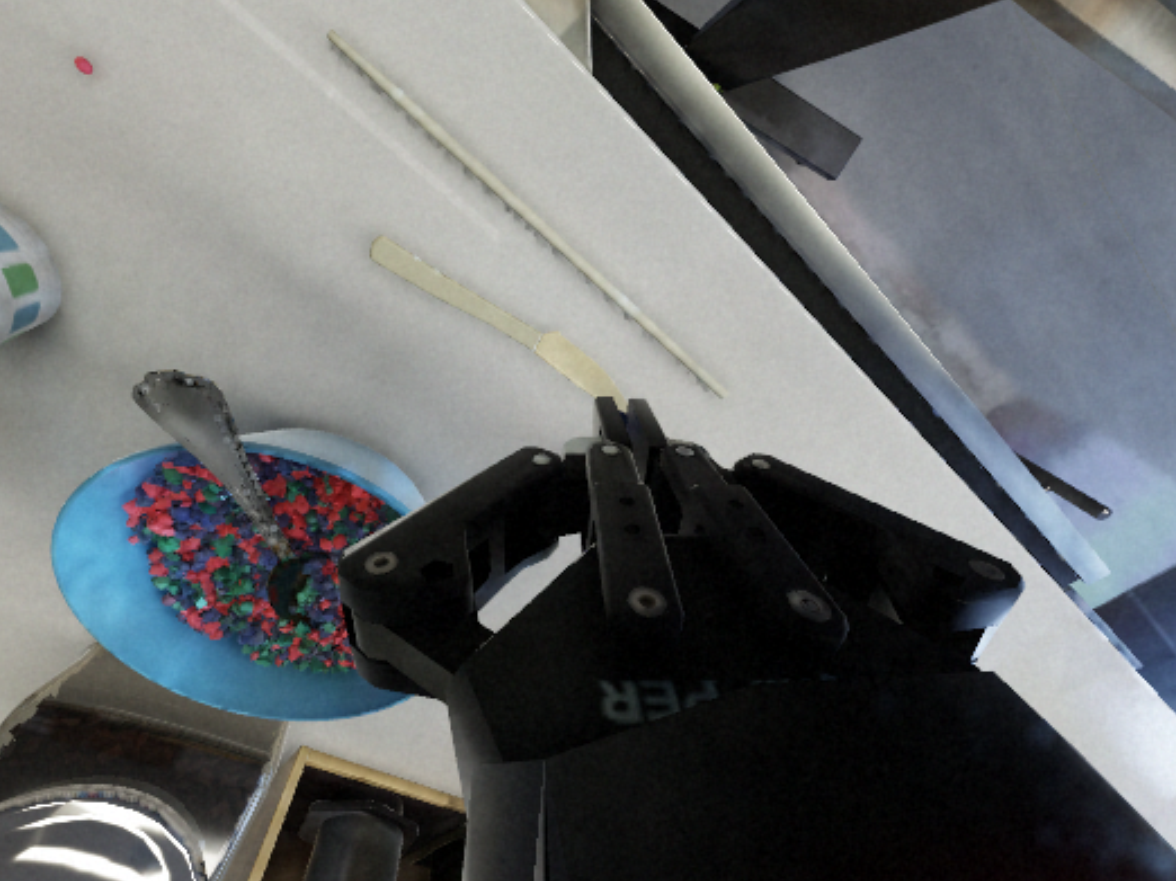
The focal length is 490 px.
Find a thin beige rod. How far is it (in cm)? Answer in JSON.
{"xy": [395, 93], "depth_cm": 18.1}
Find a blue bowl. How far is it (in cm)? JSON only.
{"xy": [95, 553], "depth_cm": 22.1}
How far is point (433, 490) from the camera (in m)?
0.276
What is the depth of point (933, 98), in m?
0.923
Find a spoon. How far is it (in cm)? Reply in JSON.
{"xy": [219, 445], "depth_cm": 17.4}
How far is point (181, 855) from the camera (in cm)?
23.4
